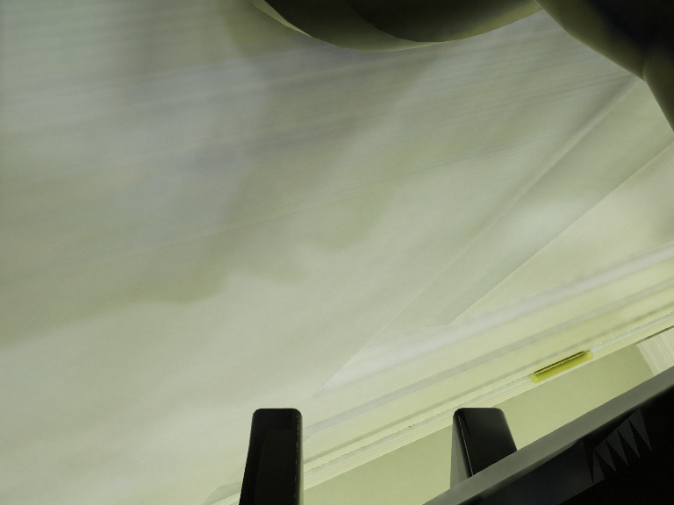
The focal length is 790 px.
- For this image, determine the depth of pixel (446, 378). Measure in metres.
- Roughly 0.523 metres.
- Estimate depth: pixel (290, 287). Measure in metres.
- Roughly 0.174 metres.
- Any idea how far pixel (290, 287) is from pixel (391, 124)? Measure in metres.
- Roughly 0.064 metres.
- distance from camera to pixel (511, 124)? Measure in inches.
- Roughly 5.5 inches.
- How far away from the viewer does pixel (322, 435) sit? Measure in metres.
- Roughly 0.512 metres.
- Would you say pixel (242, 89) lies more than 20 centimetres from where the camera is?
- No.
